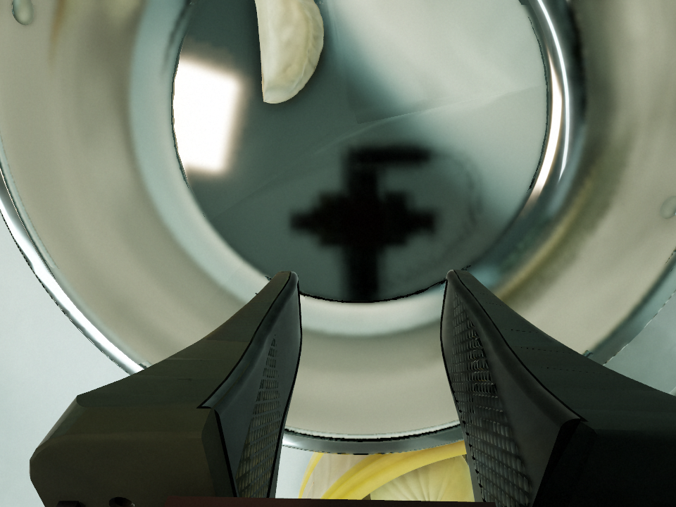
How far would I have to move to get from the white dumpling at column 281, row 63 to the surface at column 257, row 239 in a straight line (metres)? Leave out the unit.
0.091
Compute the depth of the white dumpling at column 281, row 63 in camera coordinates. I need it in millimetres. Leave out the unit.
192
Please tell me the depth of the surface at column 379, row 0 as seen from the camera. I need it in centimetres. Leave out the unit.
20.4
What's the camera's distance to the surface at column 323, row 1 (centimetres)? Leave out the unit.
20.6
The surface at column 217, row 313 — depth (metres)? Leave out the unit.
0.220
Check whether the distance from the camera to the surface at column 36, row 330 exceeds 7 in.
Yes.
